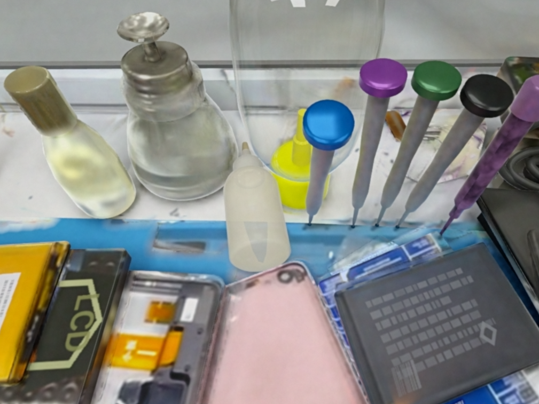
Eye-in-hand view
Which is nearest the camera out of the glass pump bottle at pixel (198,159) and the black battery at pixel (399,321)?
The black battery.
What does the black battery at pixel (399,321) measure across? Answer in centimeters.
10 cm.
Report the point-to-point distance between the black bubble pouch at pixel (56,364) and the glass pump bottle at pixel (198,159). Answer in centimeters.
13 cm.
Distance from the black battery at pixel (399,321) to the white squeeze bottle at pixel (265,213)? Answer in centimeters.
9 cm.
